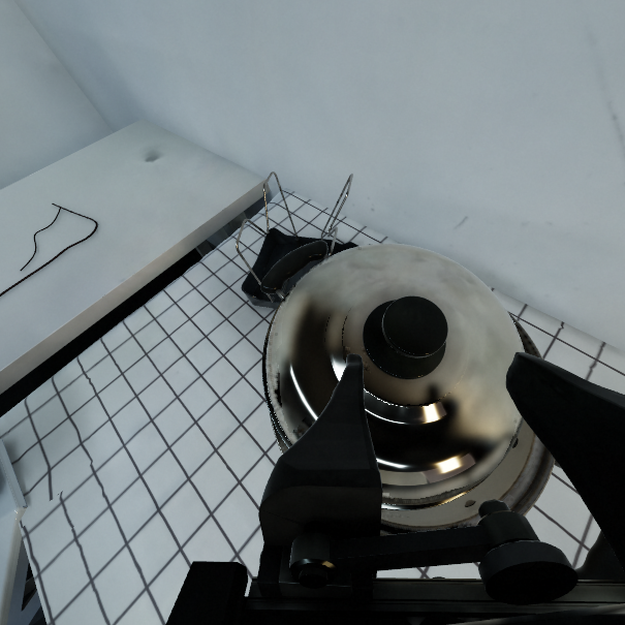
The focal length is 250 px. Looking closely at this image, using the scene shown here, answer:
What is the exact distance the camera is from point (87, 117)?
46.20 inches

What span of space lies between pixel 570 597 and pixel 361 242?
448 mm

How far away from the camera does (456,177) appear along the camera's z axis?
0.291 metres

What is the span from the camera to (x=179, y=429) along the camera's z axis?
34.4cm

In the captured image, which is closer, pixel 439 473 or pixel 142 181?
pixel 439 473

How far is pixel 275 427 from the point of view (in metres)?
0.202

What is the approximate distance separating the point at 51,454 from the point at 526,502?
1.686ft

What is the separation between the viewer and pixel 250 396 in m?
0.348

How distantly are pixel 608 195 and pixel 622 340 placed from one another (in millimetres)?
197

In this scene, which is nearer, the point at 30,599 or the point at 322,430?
the point at 322,430

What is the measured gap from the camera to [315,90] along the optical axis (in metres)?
0.346

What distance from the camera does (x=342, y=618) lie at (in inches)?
1.88

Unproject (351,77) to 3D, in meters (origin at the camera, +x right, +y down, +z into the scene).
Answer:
(0.052, -0.283, 0.299)

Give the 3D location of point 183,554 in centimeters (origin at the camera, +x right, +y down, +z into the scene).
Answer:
(-12.9, 25.0, 28.0)

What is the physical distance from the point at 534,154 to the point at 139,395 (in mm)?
545

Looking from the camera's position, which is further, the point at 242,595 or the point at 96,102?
the point at 96,102

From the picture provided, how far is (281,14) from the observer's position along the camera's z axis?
0.307m
